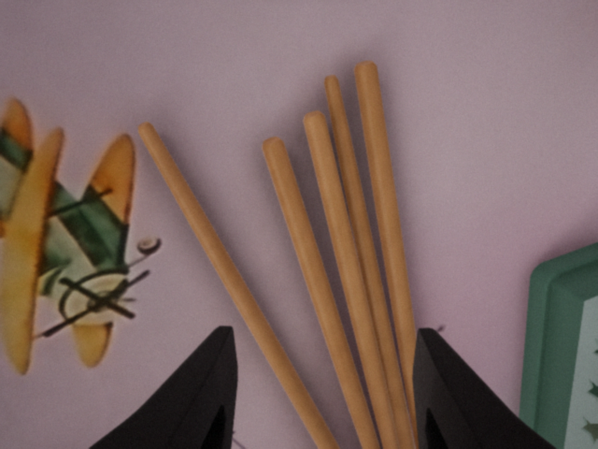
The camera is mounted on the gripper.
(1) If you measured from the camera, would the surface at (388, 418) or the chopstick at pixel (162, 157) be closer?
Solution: Going with the chopstick at pixel (162, 157).
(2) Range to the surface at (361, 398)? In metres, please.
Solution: Roughly 0.194 m.
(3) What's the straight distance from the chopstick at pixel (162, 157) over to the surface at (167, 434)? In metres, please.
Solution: Somewhere around 0.080 m.
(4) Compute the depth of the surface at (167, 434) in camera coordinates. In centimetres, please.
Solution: It's 7.0 cm away.
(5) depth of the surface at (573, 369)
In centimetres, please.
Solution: Close to 20.8 cm.
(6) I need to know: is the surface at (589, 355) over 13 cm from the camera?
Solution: Yes
